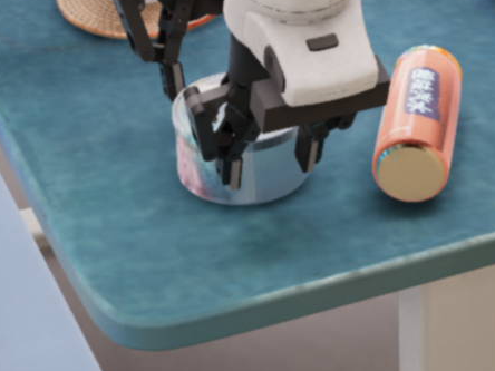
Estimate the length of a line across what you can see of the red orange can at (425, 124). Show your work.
True size ≈ 5.8 cm
Edges: (381, 116), (455, 130)
Apparent size = √((455 − 381)² + (130 − 116)²) = 75 px
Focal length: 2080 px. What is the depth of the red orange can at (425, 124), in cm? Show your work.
Depth = focal length × true size / apparent size = 2080 × 5.8 / 75 = 160.9 cm
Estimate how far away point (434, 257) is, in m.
1.52
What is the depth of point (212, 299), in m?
1.48
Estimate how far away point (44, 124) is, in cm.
169.3
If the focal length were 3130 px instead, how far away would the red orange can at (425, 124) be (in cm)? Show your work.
Depth = focal length × true size / apparent size = 3130 × 5.8 / 75 = 242.1 cm
